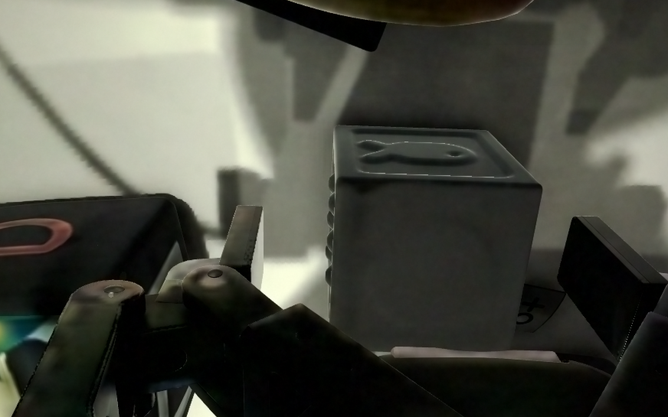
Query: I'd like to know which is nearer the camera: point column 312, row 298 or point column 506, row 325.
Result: point column 506, row 325
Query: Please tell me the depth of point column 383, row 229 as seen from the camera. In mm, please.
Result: 152
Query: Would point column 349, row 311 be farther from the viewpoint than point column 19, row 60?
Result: No
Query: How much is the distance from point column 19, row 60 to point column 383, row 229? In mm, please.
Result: 135
